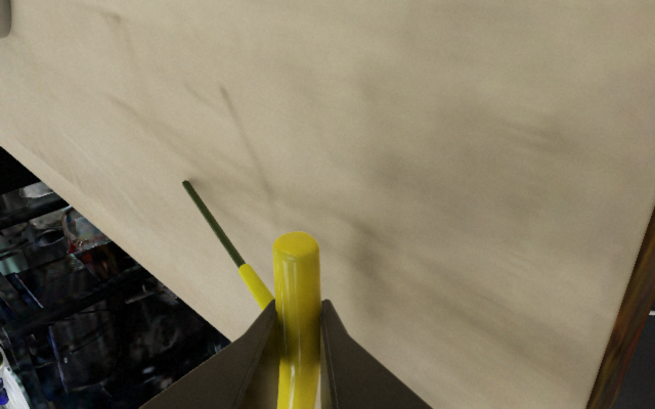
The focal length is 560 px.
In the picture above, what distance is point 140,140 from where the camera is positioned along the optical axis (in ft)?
0.87

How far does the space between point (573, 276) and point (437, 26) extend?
6.4cm

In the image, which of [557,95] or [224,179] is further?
[224,179]

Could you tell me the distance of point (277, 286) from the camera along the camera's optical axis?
6.02 inches

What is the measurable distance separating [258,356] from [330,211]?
6.3 centimetres

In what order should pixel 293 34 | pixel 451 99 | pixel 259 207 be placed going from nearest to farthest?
pixel 451 99
pixel 293 34
pixel 259 207

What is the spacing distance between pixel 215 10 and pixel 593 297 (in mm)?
141

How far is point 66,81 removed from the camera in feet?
1.01

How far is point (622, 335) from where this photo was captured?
0.440ft

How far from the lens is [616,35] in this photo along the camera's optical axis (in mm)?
100

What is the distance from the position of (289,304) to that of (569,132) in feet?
0.27

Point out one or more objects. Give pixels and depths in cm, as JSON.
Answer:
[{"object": "yellow handled hex key", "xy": [303, 264], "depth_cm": 14.6}]

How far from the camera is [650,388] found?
3.638ft

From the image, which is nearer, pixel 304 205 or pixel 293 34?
pixel 293 34

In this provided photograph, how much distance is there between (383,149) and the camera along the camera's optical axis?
0.15 meters

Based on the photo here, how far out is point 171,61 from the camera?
0.712 ft

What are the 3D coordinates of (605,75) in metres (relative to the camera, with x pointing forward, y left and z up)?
(0.104, -0.052, 0.024)

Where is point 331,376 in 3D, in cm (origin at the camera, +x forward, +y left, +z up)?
(12.0, -0.1, -3.7)
